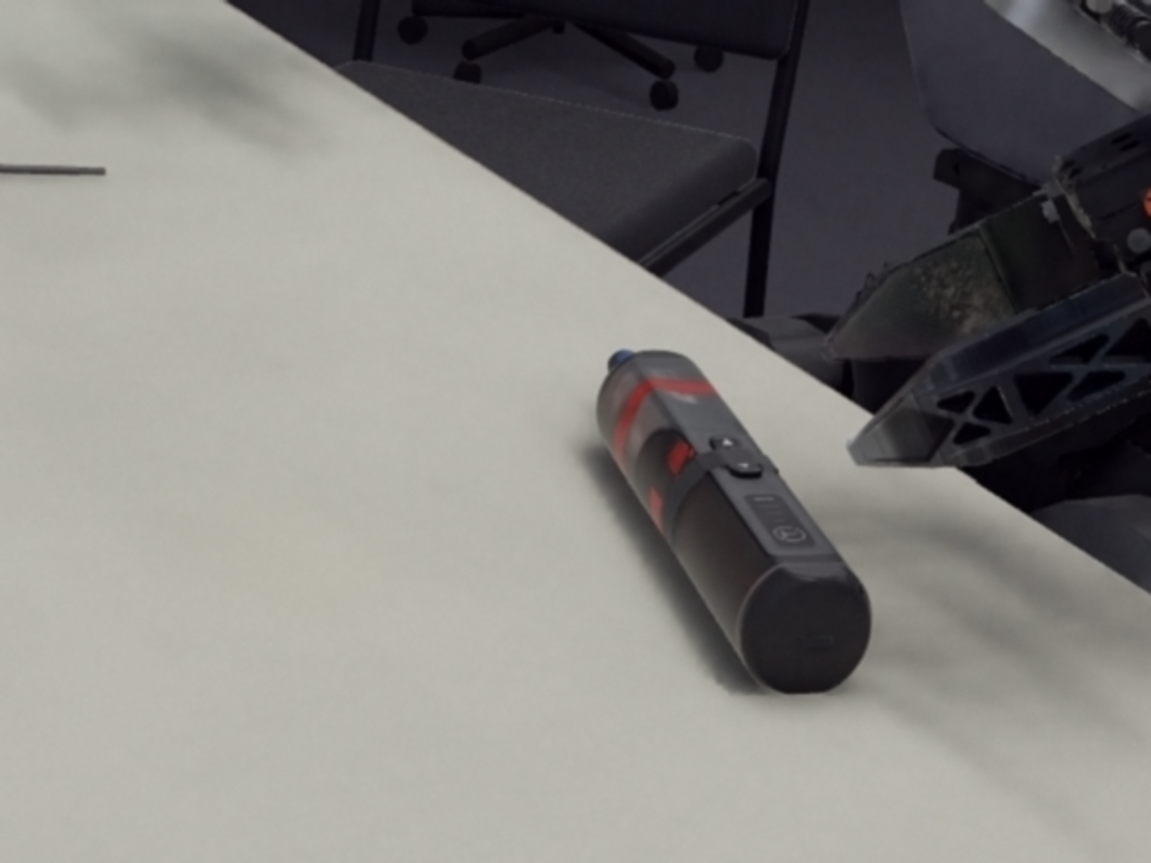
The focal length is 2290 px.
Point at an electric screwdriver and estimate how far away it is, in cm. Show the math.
Position in the image: (729, 479)
Edge pixels: (674, 552), (785, 481)
Span in pixels = √((785 − 674)² + (552 − 481)²) = 132 px
Real span ≈ 3.4 cm
Depth = focal length × real span ÷ span in pixels = 2290 × 3.4 ÷ 132 = 59.0 cm
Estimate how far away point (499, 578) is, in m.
0.595
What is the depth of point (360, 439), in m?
0.670
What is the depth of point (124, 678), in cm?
52.6
